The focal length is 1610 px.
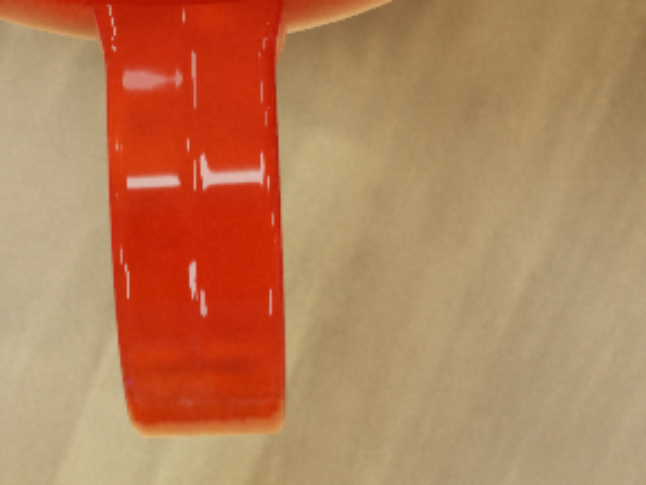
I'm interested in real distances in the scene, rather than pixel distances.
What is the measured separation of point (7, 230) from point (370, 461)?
0.212 ft

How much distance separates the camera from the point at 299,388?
9.30 inches

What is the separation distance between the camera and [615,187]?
0.227 meters

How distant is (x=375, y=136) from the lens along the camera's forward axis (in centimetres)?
22.2

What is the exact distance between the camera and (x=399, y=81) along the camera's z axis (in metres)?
0.219

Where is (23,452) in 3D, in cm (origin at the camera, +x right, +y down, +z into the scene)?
(-4.5, 3.2, 23.8)

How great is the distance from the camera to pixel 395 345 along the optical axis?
23.4cm

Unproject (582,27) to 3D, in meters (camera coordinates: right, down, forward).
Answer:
(0.035, -0.029, 0.218)

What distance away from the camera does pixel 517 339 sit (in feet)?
0.771

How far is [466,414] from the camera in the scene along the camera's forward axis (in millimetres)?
239

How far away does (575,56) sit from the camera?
8.62 inches

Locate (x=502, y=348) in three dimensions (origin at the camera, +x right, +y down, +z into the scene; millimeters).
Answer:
(26, 15, 235)

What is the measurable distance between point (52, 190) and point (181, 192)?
9.5 cm

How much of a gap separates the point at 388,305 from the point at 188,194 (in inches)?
4.09

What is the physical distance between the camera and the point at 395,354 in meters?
0.235
